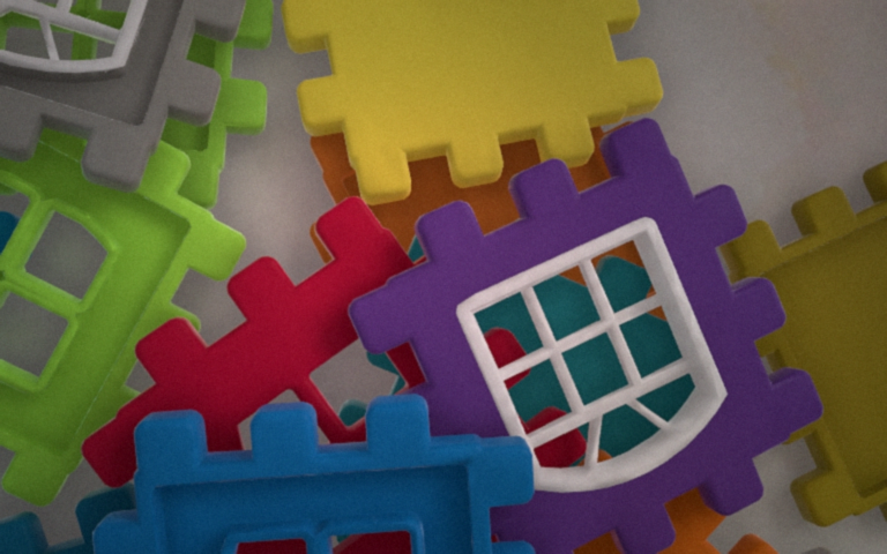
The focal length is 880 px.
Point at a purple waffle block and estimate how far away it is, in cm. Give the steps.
Pixel: (648, 185)
Endpoints: (509, 180), (671, 545)
Span in pixels = sqrt((671 - 509)^2 + (545 - 180)^2) = 399 px
Real span ≈ 5.5 cm
Depth = focal length * real span / span in pixels = 880 * 5.5 / 399 = 12.1 cm
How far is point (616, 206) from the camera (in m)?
0.119
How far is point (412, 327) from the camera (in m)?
0.115
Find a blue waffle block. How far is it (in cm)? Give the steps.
Pixel: (173, 487)
Endpoints: (133, 473), (533, 473)
Span in pixels = 533 - 133 = 400 px
Real span ≈ 4.9 cm
Depth = focal length * real span / span in pixels = 880 * 4.9 / 400 = 10.8 cm
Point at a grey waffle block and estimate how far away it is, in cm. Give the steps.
Pixel: (174, 88)
Endpoints: (123, 25), (123, 191)
Span in pixels = 191 - 25 = 166 px
Real span ≈ 2.4 cm
Depth = focal length * real span / span in pixels = 880 * 2.4 / 166 = 12.7 cm
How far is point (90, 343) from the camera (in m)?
0.130
